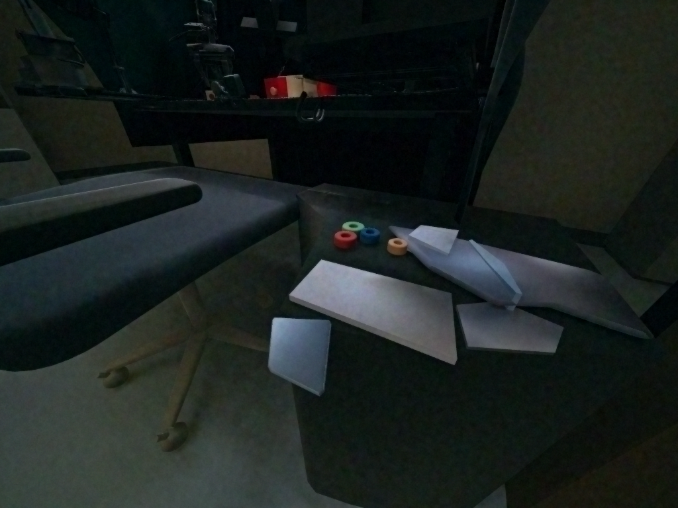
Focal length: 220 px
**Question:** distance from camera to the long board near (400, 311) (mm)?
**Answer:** 215 mm

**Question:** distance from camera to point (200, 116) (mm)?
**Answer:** 1056 mm

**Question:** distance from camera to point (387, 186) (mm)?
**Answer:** 1311 mm

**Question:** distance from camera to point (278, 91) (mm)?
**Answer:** 886 mm

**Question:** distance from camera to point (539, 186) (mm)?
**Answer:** 1545 mm

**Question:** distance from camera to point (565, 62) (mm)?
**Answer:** 1254 mm

